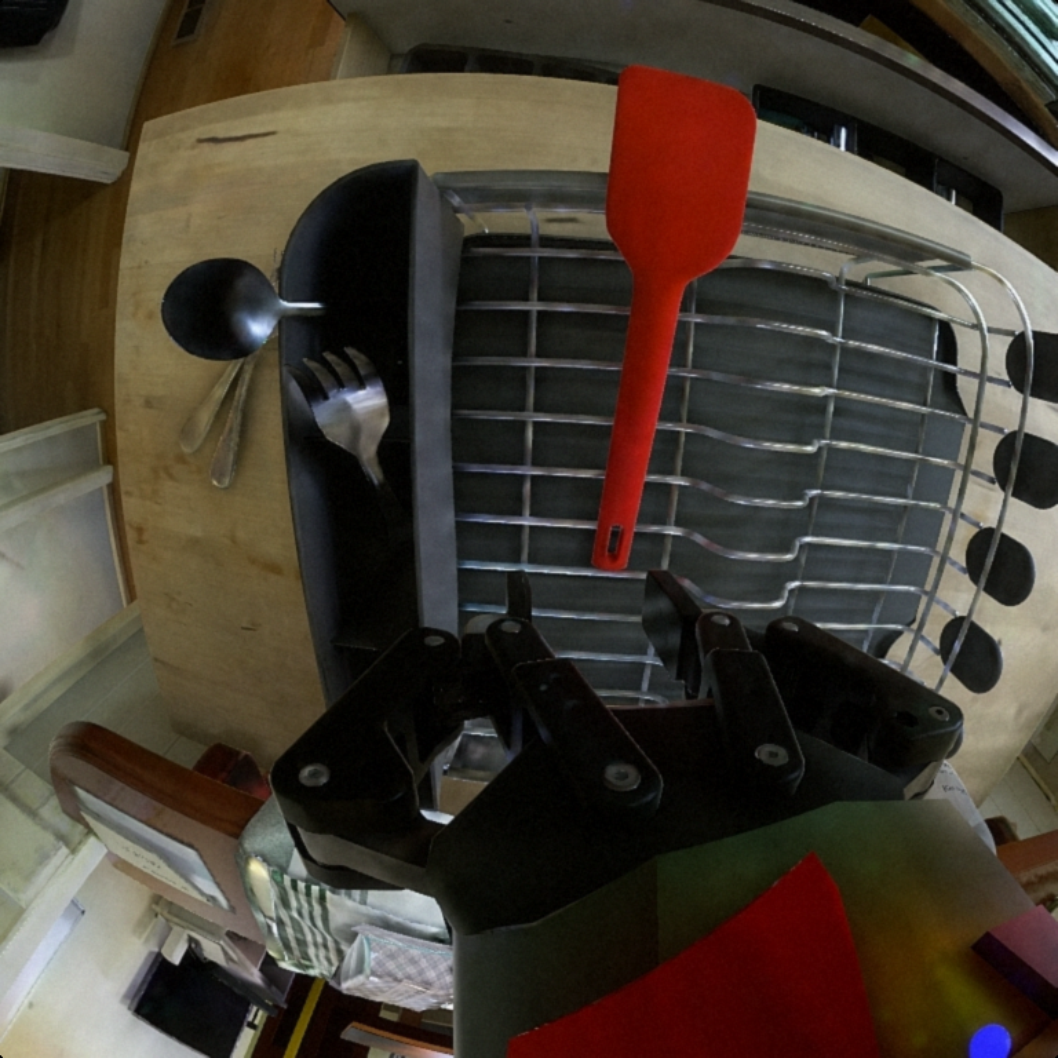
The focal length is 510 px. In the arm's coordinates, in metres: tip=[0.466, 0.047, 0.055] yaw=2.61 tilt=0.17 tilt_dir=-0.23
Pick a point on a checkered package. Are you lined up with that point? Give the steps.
Checkered package: pixel (361, 969)
Spot straight below the gripper: (583, 480)
Error right in the picture ≈ -0.133 m
Error up in the picture ≈ -0.316 m
Picture right, in the arm's axes = (cos(yaw), sin(yaw)) = (cos(2.61), sin(2.61)) = (-0.862, 0.507)
Picture up, in the arm's axes = (-sin(yaw), cos(yaw)) = (-0.507, -0.862)
Move = error right × picture right + error up × picture up = -0.133 × (-0.862, 0.507) + (-0.316) × (-0.507, -0.862) = (0.275, 0.205) m
Goal = tip + move = (0.466, 0.047) + (0.275, 0.205) = (0.741, 0.252) m
Length of the move = √(0.275² + 0.205²) = 0.343 m
Lined up (within 0.02 m)? 0.343 ≥ 0.02, so no
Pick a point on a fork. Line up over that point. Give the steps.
Fork: pixel (362, 409)
Spot straight below the gripper: (583, 480)
Error right in the picture ≈ -0.082 m
Error up in the picture ≈ 0.057 m
Picture right, in the arm's axes = (cos(yaw), sin(yaw)) = (cos(2.61), sin(2.61)) = (-0.862, 0.507)
Picture up, in the arm's axes = (-sin(yaw), cos(yaw)) = (-0.507, -0.862)
Move = error right × picture right + error up × picture up = -0.082 × (-0.862, 0.507) + 0.057 × (-0.507, -0.862) = (0.042, -0.091) m
Goal = tip + move = (0.466, 0.047) + (0.042, -0.091) = (0.508, -0.044) m
Length of the move = √(0.042² + (-0.091)²) = 0.100 m
Lined up to begin with (within 0.02 m)? 0.100 ≥ 0.02, so no
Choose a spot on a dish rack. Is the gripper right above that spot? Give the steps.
Dish rack: pixel (823, 226)
Spot straight below the gripper: (583, 480)
Error right in the picture ≈ 0.109 m
Error up in the picture ≈ 0.151 m
Picture right, in the arm's axes = (cos(yaw), sin(yaw)) = (cos(2.61), sin(2.61)) = (-0.862, 0.507)
Picture up, in the arm's axes = (-sin(yaw), cos(yaw)) = (-0.507, -0.862)
Move = error right × picture right + error up × picture up = 0.109 × (-0.862, 0.507) + 0.151 × (-0.507, -0.862) = (-0.171, -0.075) m
Goal = tip + move = (0.466, 0.047) + (-0.171, -0.075) = (0.295, -0.028) m
Length of the move = √((-0.171)² + (-0.075)²) = 0.187 m
Lined up (within 0.02 m)? 0.187 ≥ 0.02, so no
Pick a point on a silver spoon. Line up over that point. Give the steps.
Silver spoon: pixel (247, 309)
Spot straight below the gripper: (583, 480)
Error right in the picture ≈ -0.121 m
Error up in the picture ≈ 0.097 m
Picture right, in the arm's axes = (cos(yaw), sin(yaw)) = (cos(2.61), sin(2.61)) = (-0.862, 0.507)
Picture up, in the arm's axes = (-sin(yaw), cos(yaw)) = (-0.507, -0.862)
Move = error right × picture right + error up × picture up = -0.121 × (-0.862, 0.507) + 0.097 × (-0.507, -0.862) = (0.055, -0.145) m
Goal = tip + move = (0.466, 0.047) + (0.055, -0.145) = (0.521, -0.098) m
Length of the move = √(0.055² + (-0.145)²) = 0.155 m
Lined up to begin with (within 0.02 m)? 0.155 ≥ 0.02, so no
